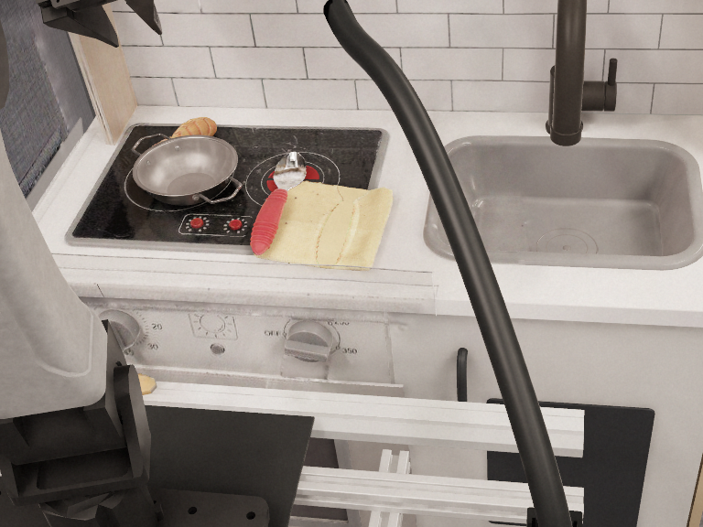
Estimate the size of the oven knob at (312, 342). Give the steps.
Actual size: about 4.0 cm
Edges: (287, 334), (330, 348)
Size in the image = sqrt((330 - 287)^2 + (348 - 334)^2) = 45 px
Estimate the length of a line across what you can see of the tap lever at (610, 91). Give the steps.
Actual size: about 5.2 cm
Edges: (609, 111), (613, 57)
Size in the image = sqrt((613 - 609)^2 + (111 - 57)^2) = 54 px
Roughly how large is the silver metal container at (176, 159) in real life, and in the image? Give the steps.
Actual size: about 9.9 cm
Edges: (132, 169), (235, 169)
Size in the image = 235 - 132 = 103 px
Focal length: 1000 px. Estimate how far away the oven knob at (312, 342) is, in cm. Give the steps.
Distance = focal length * actual size / size in the image = 1000 * 4.0 / 45 = 88.9 cm
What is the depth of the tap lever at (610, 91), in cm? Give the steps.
Distance = focal length * actual size / size in the image = 1000 * 5.2 / 54 = 96.3 cm
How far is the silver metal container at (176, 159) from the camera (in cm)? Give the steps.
Distance = focal length * actual size / size in the image = 1000 * 9.9 / 103 = 96.1 cm
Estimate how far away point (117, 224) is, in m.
0.925
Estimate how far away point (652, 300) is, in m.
0.803
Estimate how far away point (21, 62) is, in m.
1.078
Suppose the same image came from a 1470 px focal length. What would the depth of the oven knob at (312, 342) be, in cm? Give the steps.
Distance = focal length * actual size / size in the image = 1470 * 4.0 / 45 = 130.7 cm
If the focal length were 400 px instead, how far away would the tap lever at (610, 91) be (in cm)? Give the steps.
Distance = focal length * actual size / size in the image = 400 * 5.2 / 54 = 38.5 cm
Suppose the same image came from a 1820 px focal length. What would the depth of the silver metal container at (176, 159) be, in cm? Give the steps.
Distance = focal length * actual size / size in the image = 1820 * 9.9 / 103 = 174.9 cm
